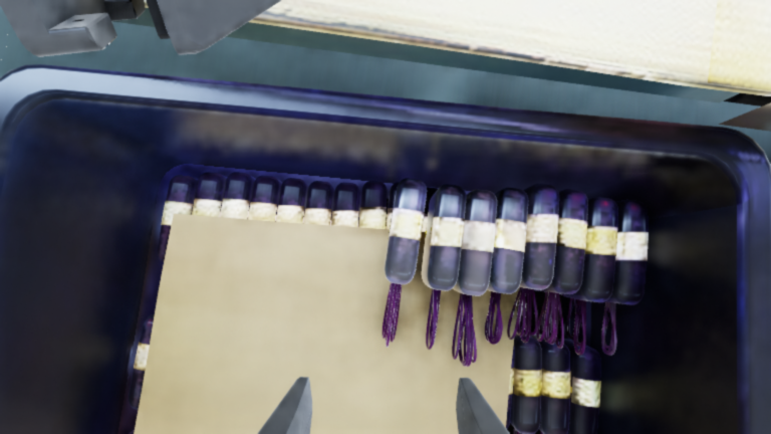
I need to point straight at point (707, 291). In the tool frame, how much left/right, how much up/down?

right 21.1 centimeters, down 6.3 centimeters

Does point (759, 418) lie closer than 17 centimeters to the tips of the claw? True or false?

false

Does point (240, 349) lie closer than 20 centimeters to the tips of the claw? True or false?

false

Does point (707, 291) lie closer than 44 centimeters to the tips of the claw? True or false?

true

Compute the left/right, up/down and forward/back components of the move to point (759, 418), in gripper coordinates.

right 21.3 centimeters, down 10.5 centimeters, forward 6.3 centimeters

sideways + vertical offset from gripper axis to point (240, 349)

left 13.1 centimeters, down 17.5 centimeters

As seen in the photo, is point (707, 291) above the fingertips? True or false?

true

